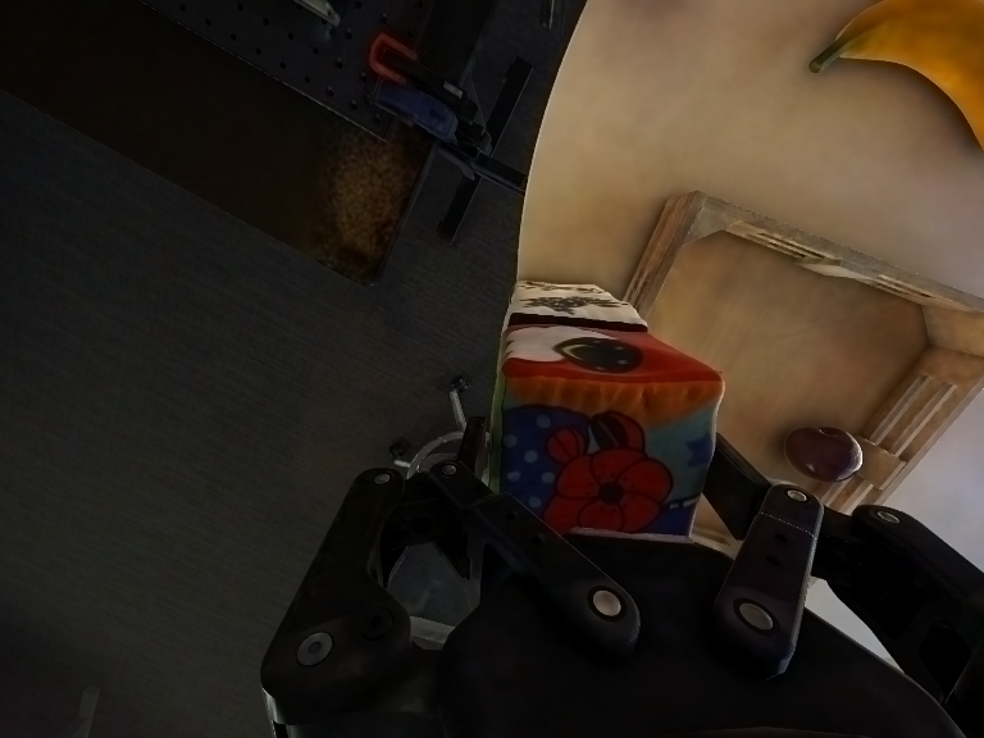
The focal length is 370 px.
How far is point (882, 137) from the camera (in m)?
0.295
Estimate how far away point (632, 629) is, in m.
0.063
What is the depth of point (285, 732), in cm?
6.5
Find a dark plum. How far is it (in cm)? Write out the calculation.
Pixel: (839, 458)
Endpoints: (823, 426), (823, 483)
Size in the image = 483 - 426 = 57 px
Actual size ~ 5.2 cm
Depth = focal length * actual size / size in the image = 370 * 5.2 / 57 = 33.8 cm
